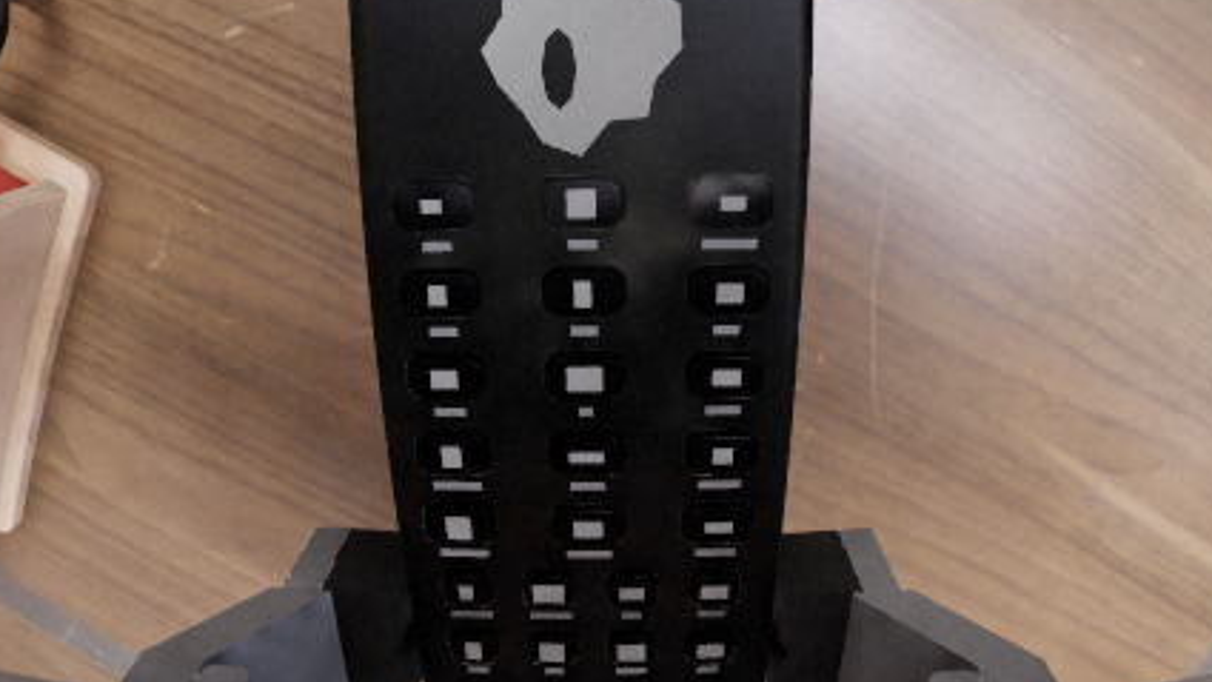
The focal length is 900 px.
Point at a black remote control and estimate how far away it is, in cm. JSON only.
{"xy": [529, 112], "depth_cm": 8.5}
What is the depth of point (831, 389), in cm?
26.7
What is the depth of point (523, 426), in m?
0.096
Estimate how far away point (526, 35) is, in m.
0.082
